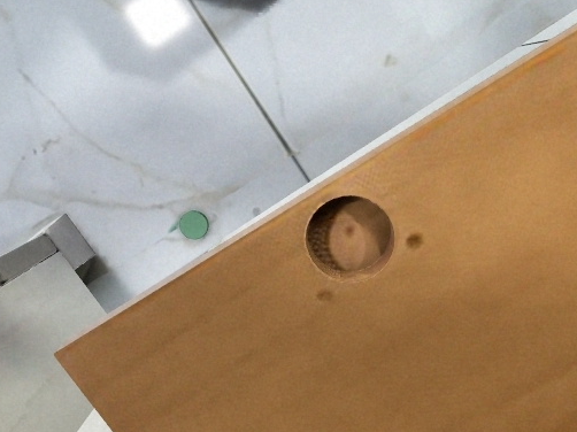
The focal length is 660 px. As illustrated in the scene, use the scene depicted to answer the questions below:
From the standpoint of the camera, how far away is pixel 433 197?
194 mm

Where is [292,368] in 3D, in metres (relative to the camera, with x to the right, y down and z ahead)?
(0.001, 0.049, 0.209)

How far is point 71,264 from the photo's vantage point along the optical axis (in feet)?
3.584

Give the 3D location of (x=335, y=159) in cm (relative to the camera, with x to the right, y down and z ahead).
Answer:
(8.0, -9.6, 113.1)

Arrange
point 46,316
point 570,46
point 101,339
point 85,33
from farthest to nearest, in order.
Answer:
point 85,33
point 46,316
point 101,339
point 570,46

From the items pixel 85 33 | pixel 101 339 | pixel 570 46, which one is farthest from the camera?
pixel 85 33

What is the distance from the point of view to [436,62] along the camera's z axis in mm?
1089

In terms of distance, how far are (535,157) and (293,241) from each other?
7.5cm

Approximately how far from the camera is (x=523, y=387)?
204 mm

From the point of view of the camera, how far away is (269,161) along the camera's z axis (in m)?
1.140

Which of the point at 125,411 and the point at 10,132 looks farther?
the point at 10,132

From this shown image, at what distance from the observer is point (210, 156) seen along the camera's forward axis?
1145mm

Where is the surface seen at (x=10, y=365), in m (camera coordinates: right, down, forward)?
(-0.337, 0.183, 0.819)

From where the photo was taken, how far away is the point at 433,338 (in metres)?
0.203

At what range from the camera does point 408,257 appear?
0.199 metres

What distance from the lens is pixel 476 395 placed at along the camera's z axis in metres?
0.206

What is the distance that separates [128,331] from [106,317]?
1.2 centimetres

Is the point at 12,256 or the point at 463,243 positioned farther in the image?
the point at 12,256

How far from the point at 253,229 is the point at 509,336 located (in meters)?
0.086

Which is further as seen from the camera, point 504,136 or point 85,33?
point 85,33

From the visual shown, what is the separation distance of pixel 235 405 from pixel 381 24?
961mm

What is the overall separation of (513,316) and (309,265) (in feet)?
0.212
